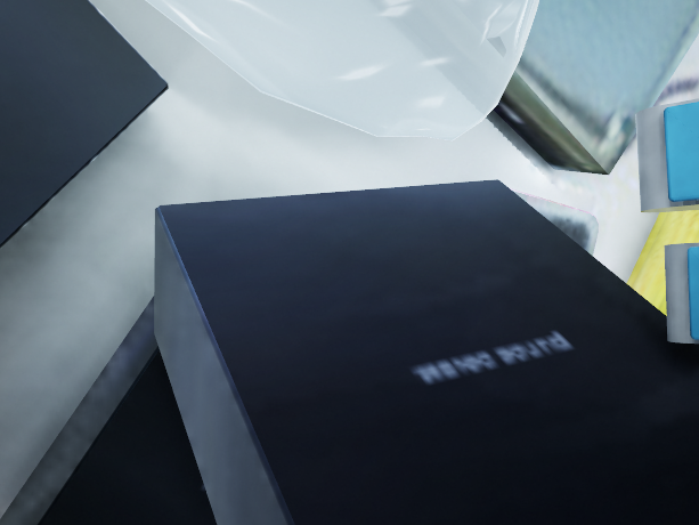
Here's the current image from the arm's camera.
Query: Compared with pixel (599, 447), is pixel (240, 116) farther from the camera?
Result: yes
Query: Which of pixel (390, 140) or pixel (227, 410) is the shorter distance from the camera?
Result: pixel (227, 410)
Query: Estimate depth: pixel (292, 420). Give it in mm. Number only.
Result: 124
